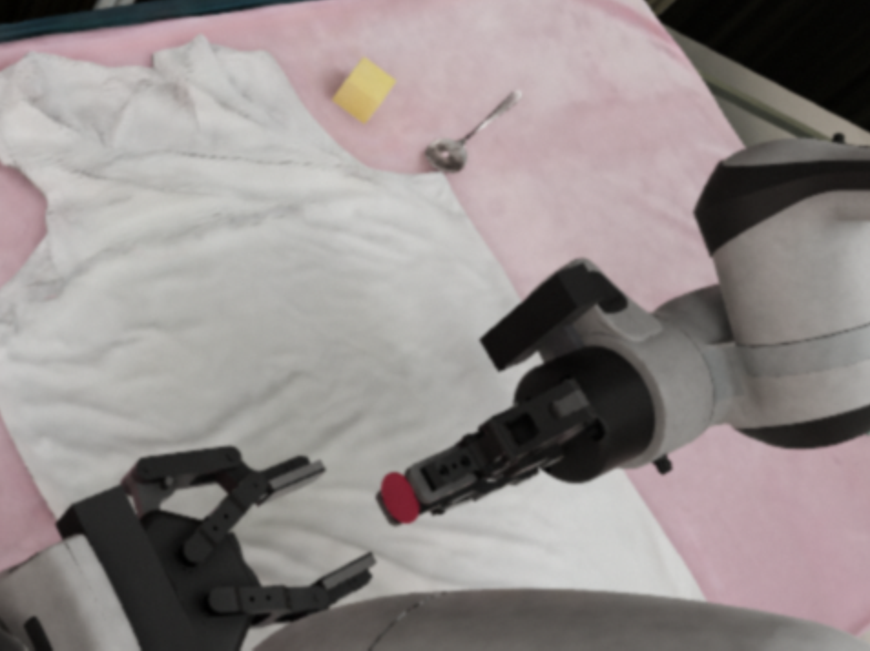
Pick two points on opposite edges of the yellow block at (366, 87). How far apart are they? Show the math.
Actual size ≈ 4.5 cm
Edges: (348, 111), (380, 69)
Size in the image = √((380 − 348)² + (111 − 69)²) = 53 px
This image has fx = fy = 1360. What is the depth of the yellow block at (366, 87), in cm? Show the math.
Distance = focal length × actual size ÷ size in the image = 1360 × 4.5 ÷ 53 = 115.5 cm
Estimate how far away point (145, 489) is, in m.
0.680
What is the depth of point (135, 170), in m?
1.029
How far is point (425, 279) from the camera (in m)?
1.109
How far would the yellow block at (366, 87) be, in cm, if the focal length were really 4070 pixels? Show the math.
Distance = focal length × actual size ÷ size in the image = 4070 × 4.5 ÷ 53 = 345.6 cm
